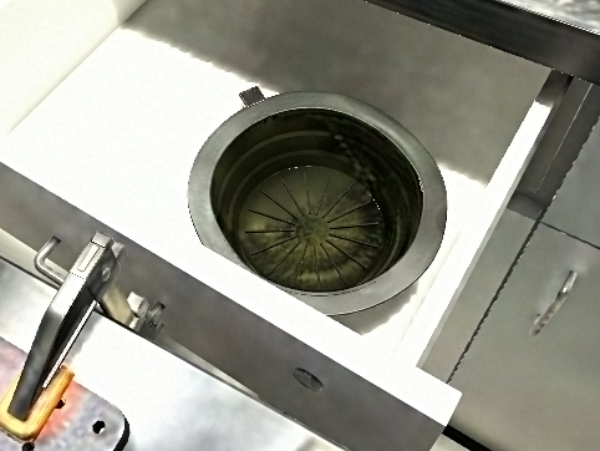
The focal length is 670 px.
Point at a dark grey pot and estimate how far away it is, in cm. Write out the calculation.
Position in the image: (360, 234)
Edge pixels: (211, 132), (434, 258)
Size in pixels = √((434 − 211)² + (258 − 132)²) = 256 px
True size ≈ 19.1 cm
Depth = focal length × true size ÷ size in pixels = 670 × 19.1 ÷ 256 = 50.0 cm
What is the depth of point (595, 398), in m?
0.723
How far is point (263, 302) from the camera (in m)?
0.364
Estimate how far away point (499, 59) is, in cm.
63.7
